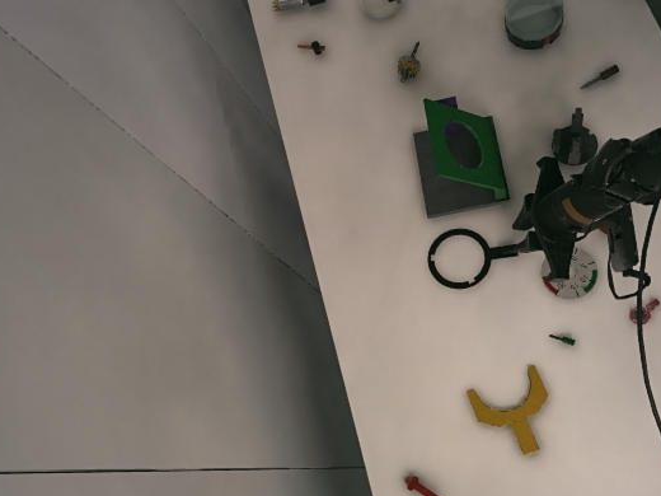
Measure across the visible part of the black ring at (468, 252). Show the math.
Physical size ~ 8.7 cm
Endpoints: (452, 228), (485, 276)
Apparent size = sqrt((485 - 452)**2 + (276 - 228)**2) = 58 px
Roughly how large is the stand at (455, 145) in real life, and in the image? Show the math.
Physical size ~ 16.8 cm
Endpoints: (446, 98), (469, 210)
Apparent size = sqrt((469 - 446)**2 + (210 - 98)**2) = 114 px
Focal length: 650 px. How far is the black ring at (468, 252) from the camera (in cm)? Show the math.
Distance = focal length * physical size / apparent size = 650 * 8.7 / 58 = 97.5 cm
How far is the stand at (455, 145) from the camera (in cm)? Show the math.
Distance = focal length * physical size / apparent size = 650 * 16.8 / 114 = 95.8 cm
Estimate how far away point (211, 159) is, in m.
1.045
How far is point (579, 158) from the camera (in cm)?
93.6
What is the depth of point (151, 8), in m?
1.003
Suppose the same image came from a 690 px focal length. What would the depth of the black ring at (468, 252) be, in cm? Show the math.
Distance = focal length * physical size / apparent size = 690 * 8.7 / 58 = 103.5 cm
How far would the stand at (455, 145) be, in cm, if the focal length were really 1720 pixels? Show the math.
Distance = focal length * physical size / apparent size = 1720 * 16.8 / 114 = 253.5 cm
